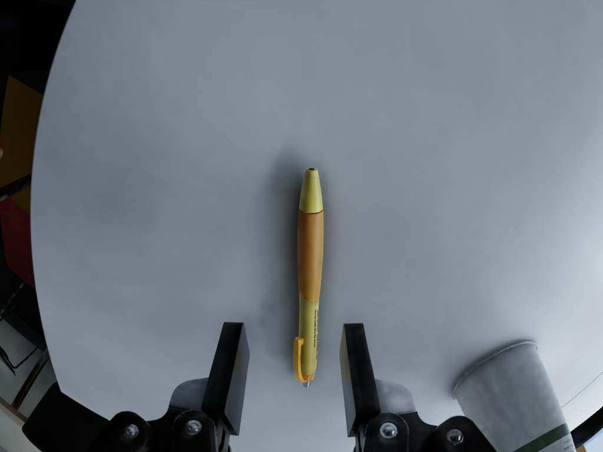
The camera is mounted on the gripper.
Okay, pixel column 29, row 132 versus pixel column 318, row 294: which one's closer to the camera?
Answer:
pixel column 318, row 294
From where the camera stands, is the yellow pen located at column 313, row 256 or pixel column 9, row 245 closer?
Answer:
yellow pen located at column 313, row 256
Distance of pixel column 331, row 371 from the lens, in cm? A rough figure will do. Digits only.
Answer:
17
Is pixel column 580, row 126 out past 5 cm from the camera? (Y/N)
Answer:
Y
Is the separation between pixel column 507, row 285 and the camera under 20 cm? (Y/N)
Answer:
Y
